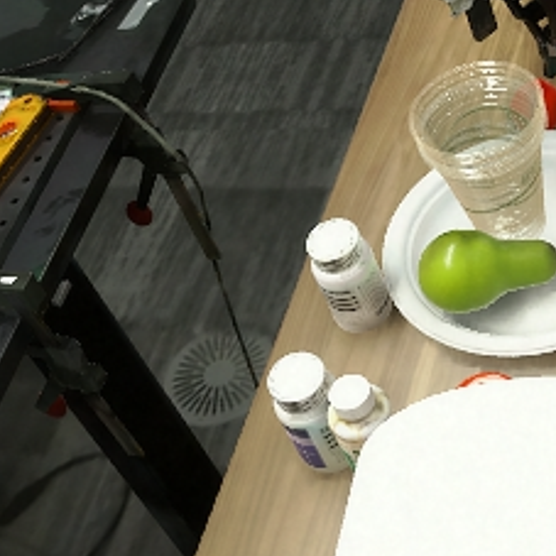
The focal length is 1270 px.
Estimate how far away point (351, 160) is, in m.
1.095
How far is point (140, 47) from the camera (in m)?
1.227
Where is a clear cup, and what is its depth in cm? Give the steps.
Pixel: (439, 123)
Edge pixels: (409, 110), (541, 110)
Apparent span = 541 - 409 = 132 px
Physical span ~ 9.3 cm
Distance = focal length * physical span / apparent span = 1270 * 9.3 / 132 = 89.5 cm
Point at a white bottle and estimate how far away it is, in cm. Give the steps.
Pixel: (366, 287)
Edge pixels: (325, 302), (382, 276)
Apparent span = sqrt((382 - 325)**2 + (302 - 276)**2) = 63 px
Physical span ~ 4.6 cm
Distance = focal length * physical span / apparent span = 1270 * 4.6 / 63 = 92.7 cm
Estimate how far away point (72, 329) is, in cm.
122.2
